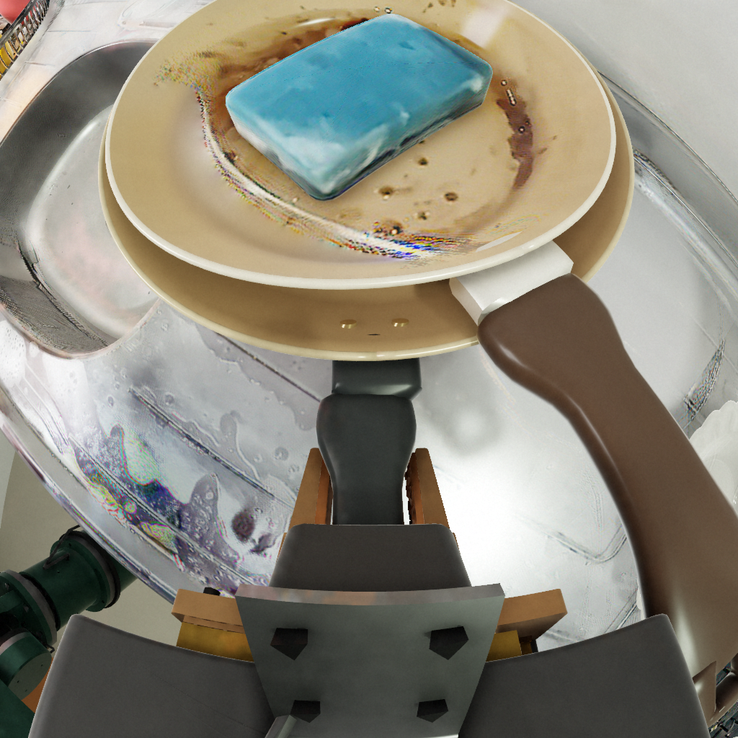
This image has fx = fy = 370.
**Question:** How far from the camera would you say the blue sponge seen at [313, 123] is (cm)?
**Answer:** It's roughly 11.7 centimetres from the lens.

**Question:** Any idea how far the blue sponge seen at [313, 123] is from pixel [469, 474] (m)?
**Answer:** Approximately 0.211 metres.

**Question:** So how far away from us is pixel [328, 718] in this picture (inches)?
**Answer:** Maybe 1.3 inches.

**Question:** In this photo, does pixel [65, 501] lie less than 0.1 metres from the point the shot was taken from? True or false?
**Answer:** False

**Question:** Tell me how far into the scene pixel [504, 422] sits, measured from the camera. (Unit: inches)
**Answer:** Roughly 8.9 inches from the viewpoint.

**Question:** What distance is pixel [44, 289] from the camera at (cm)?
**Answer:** Around 32.2 centimetres.

